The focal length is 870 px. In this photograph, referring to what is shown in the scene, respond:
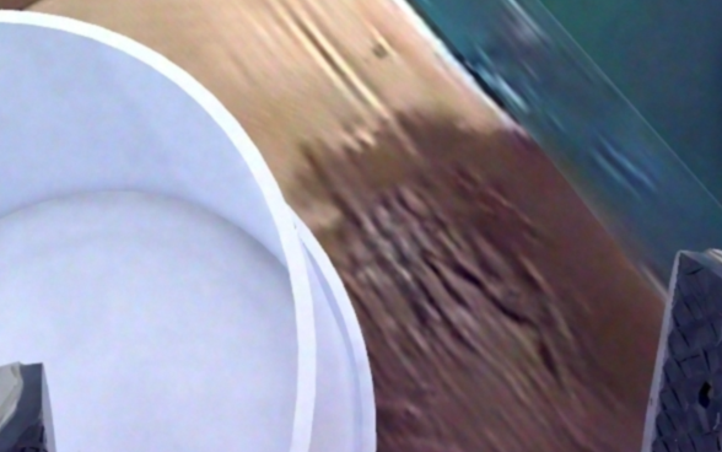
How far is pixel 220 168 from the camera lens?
19.9cm

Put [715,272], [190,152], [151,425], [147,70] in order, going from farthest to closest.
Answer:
[151,425]
[190,152]
[147,70]
[715,272]

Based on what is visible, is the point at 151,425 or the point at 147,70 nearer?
the point at 147,70

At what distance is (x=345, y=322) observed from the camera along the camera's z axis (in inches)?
8.17

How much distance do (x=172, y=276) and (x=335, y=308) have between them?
5.4 cm

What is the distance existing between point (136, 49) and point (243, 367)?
0.305 ft

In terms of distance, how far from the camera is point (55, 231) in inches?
9.89

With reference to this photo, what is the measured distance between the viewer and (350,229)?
30.7cm

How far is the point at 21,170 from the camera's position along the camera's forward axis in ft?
0.771

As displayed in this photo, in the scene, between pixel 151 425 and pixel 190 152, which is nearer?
pixel 190 152

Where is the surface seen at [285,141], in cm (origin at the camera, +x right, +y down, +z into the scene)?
(-2.8, -3.1, 31.8)

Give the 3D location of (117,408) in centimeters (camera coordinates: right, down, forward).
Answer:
(-6.5, 4.8, 23.0)

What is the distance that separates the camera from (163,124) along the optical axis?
199mm

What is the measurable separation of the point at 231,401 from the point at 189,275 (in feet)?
0.124

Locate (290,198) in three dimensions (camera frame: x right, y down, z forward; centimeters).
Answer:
(-2.5, -1.0, 31.1)

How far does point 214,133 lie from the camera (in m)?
0.175

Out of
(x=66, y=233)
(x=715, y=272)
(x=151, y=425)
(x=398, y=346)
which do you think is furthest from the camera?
(x=398, y=346)

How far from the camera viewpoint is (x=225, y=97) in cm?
32.5

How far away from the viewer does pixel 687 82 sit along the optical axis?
0.347 meters

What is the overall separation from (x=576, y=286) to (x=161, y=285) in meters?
0.143

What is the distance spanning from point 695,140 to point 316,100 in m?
0.148

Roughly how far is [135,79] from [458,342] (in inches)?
6.03

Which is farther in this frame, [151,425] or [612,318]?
[612,318]
